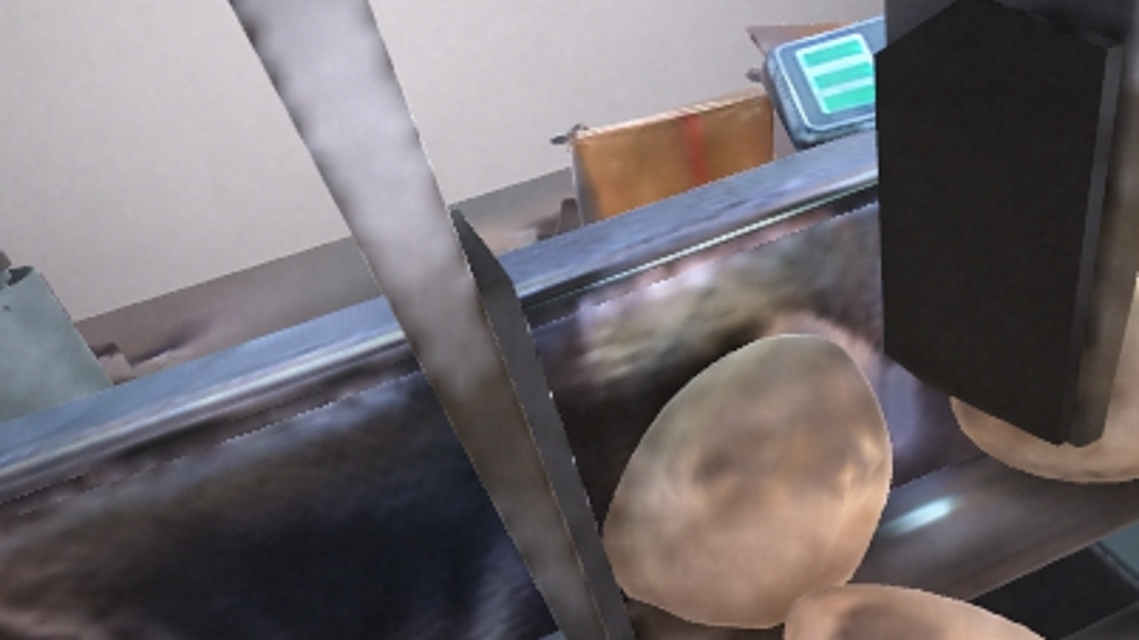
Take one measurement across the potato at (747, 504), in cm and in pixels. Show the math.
Actual size ≈ 4.5 cm
Edge pixels: (699, 622), (818, 334)
Size in pixels = √((818 − 699)² + (622 − 334)²) = 312 px
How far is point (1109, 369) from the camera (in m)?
0.072
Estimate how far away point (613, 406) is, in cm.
10.0
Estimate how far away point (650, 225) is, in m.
0.108
